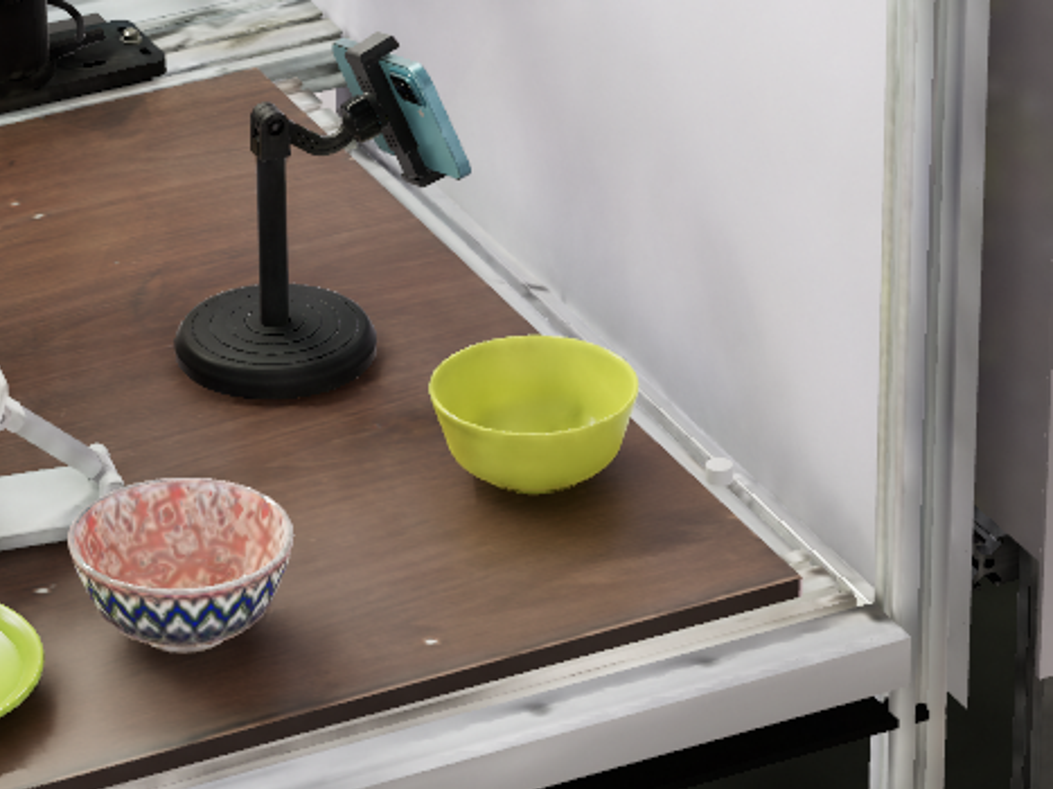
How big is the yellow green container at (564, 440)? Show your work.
Real size: about 10.4 cm
Edge pixels: (437, 414), (631, 414)
Size in the image = 631 - 437 = 194 px
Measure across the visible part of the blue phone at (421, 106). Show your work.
Real size: about 7.4 cm
Edge pixels: (398, 56), (453, 177)
Size in the image = sqrt((453 - 398)^2 + (177 - 56)^2) = 133 px
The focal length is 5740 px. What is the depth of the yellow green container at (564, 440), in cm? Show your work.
Depth = focal length * real size / size in the image = 5740 * 10.4 / 194 = 307.7 cm
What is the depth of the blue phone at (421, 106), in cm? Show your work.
Depth = focal length * real size / size in the image = 5740 * 7.4 / 133 = 319.4 cm
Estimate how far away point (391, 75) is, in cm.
318.2
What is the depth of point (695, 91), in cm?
317.9
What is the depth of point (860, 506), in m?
3.110
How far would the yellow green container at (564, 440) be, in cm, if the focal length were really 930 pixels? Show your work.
Depth = focal length * real size / size in the image = 930 * 10.4 / 194 = 49.9 cm
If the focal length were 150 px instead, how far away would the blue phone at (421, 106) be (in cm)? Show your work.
Depth = focal length * real size / size in the image = 150 * 7.4 / 133 = 8.3 cm
